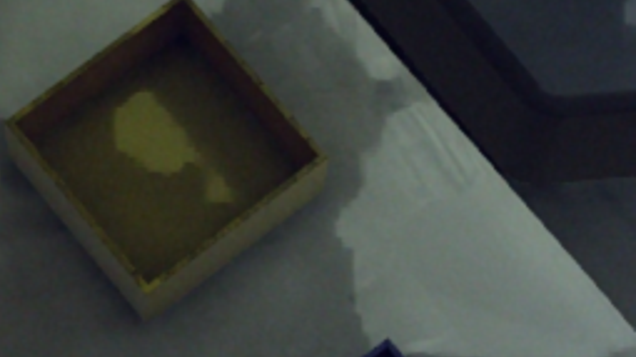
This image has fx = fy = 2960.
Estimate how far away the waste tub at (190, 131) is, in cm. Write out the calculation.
Physical span ≈ 13.7 cm
Opposite edges: (89, 60), (244, 249)
Span in the image = √((244 - 89)² + (249 - 60)²) = 244 px
Depth = focal length × physical span / span in the image = 2960 × 13.7 / 244 = 166.2 cm
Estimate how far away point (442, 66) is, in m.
2.164
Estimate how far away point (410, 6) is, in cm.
214.7
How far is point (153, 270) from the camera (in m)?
1.664
